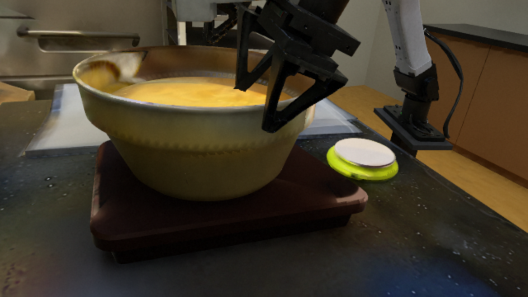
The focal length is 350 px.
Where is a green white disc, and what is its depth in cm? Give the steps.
Pixel: (357, 157)
Endpoints: (328, 151), (398, 168)
Apparent span = sqrt((398 - 328)^2 + (168 - 151)^2) = 72 px
Real span ≈ 13.5 cm
Depth = focal length * real span / apparent span = 350 * 13.5 / 72 = 65.6 cm
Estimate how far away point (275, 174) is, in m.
0.47
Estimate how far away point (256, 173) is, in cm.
42.2
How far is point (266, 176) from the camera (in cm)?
44.6
